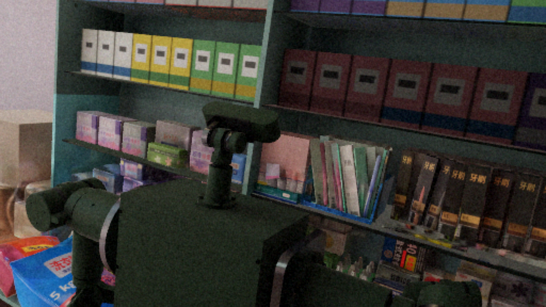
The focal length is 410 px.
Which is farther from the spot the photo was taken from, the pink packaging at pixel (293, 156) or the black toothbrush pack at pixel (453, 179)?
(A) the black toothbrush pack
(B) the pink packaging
B
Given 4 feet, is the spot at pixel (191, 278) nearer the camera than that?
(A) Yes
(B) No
A
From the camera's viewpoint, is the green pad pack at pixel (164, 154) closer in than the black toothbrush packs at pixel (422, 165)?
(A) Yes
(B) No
B
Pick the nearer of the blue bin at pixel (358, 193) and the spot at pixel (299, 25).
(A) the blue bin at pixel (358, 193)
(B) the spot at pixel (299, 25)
A
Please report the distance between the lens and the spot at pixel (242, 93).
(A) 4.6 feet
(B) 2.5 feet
A
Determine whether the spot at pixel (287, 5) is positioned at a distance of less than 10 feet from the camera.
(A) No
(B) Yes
B
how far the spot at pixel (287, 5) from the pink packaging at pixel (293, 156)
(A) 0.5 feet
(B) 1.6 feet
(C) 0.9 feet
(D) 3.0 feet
B
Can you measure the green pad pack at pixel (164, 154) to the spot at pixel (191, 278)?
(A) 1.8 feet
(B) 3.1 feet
B
